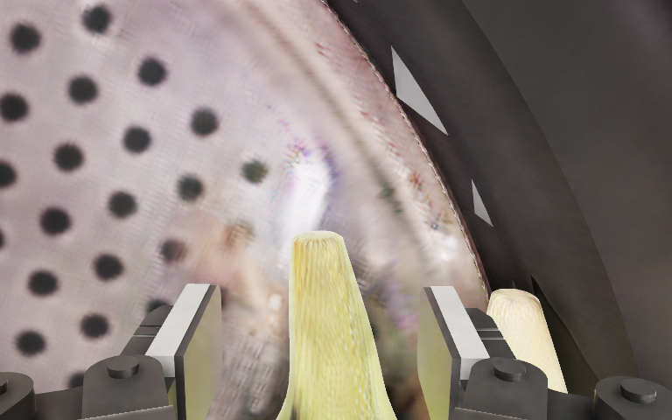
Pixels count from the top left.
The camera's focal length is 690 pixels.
Depth estimate for the spot at <535, 274>, please. Answer in centimetres. Tell me briefly. -> Close to 16.9 centimetres.
How far is the spot at <158, 62> from me, looking through this camera, in centimetres? Tell me briefly. -> Depth: 16.4 centimetres.
Find the depth of the spot at <100, 310>. Answer in centimetres. Tell me briefly. -> Roughly 17.7 centimetres from the viewpoint.
How far away from the viewer does the spot at <569, 261> sit, in centimetres? Tell me briefly. -> Approximately 15.2 centimetres.
The spot at <45, 108> is less than 27 centimetres from camera, true? Reply YES or NO. -> YES
Distance of the spot at <538, 197> from the lens, in centimetres? Tell me briefly. -> Depth: 15.0 centimetres.
Estimate how far the spot at <535, 274> lies from the spot at <158, 62> in the physical scene. Answer in centimetres. Tell me briefly. -> Best guess: 10.5 centimetres.
camera to the spot at <552, 143> distance pls
Answer in centimetres. Tell me briefly. -> That's 13.4 centimetres.
